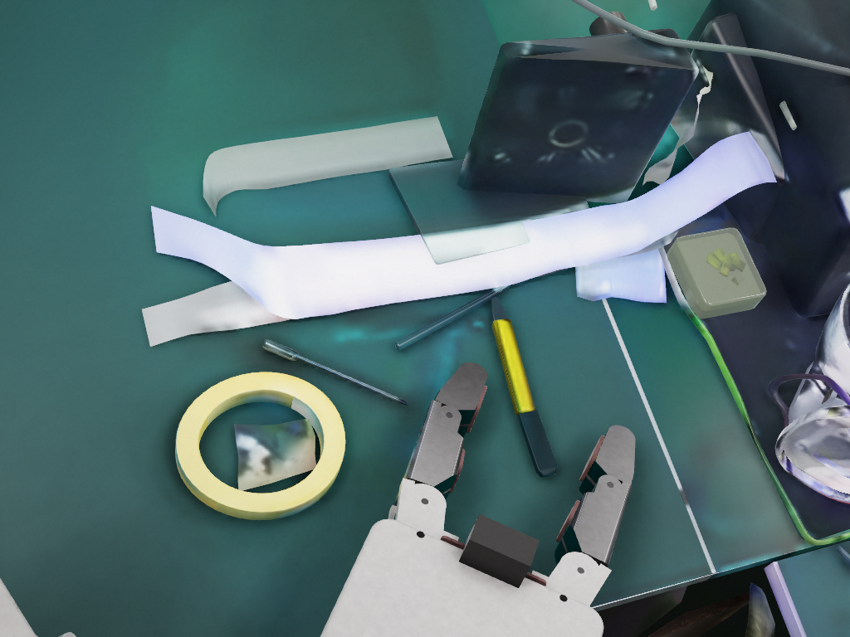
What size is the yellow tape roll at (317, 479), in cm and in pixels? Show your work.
Actual size ≈ 11.6 cm
Edges: (175, 445), (345, 445)
Size in pixels = 345 - 175 = 170 px
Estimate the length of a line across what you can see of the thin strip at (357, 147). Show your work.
Actual size ≈ 20.2 cm
Edges: (203, 186), (441, 127)
Size in pixels = sqrt((441 - 203)^2 + (186 - 127)^2) = 245 px
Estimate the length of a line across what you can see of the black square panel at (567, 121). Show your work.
Actual size ≈ 25.4 cm
Edges: (397, 193), (698, 66)
Size in pixels = sqrt((698 - 397)^2 + (193 - 66)^2) = 327 px
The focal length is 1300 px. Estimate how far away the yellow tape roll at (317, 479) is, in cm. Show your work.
Depth = focal length * actual size / size in pixels = 1300 * 11.6 / 170 = 88.7 cm
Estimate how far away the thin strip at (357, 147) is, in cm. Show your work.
Depth = focal length * actual size / size in pixels = 1300 * 20.2 / 245 = 107.2 cm
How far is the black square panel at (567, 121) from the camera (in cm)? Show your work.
Depth = focal length * actual size / size in pixels = 1300 * 25.4 / 327 = 101.0 cm
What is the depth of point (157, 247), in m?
0.969
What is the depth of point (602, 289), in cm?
102.1
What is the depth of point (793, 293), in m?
1.018
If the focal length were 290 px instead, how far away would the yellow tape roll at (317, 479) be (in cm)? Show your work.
Depth = focal length * actual size / size in pixels = 290 * 11.6 / 170 = 19.8 cm
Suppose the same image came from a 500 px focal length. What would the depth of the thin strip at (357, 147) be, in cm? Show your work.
Depth = focal length * actual size / size in pixels = 500 * 20.2 / 245 = 41.2 cm
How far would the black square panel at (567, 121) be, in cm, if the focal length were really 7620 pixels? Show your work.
Depth = focal length * actual size / size in pixels = 7620 * 25.4 / 327 = 591.9 cm
